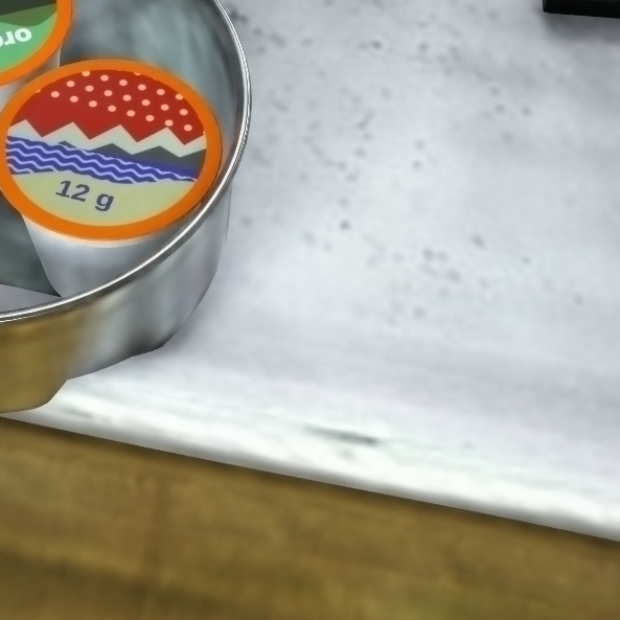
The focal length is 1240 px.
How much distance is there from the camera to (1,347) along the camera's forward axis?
0.251 metres

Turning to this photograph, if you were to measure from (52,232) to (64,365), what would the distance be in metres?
0.029

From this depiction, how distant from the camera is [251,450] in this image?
0.911 ft

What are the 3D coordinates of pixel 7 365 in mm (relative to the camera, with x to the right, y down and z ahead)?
(-63, 12, 258)

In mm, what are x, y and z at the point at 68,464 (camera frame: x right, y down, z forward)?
(-55, 35, 282)

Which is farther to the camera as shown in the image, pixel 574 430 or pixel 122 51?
pixel 122 51

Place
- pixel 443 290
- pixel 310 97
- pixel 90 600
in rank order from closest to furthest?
pixel 90 600
pixel 443 290
pixel 310 97

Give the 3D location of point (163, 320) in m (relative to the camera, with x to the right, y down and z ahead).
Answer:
(-0.033, 0.002, 0.278)

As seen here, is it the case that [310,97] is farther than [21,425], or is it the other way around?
[310,97]

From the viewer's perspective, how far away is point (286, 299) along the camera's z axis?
1.013ft

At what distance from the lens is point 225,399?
0.273 metres

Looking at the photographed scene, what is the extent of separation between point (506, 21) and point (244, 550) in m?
0.181

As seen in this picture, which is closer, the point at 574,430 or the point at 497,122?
the point at 574,430

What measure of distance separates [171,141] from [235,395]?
58mm

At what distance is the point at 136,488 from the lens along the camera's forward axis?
0.281 m

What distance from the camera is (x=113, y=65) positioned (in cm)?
28.2

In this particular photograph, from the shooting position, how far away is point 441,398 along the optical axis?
29.0 cm

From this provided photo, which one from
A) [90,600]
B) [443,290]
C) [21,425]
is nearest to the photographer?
[90,600]

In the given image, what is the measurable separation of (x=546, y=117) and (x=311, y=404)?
12.3 cm

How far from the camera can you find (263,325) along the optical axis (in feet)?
0.997

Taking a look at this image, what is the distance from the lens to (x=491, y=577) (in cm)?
27.7

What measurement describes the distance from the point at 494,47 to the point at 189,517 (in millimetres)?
168

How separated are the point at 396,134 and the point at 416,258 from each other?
4.1 centimetres
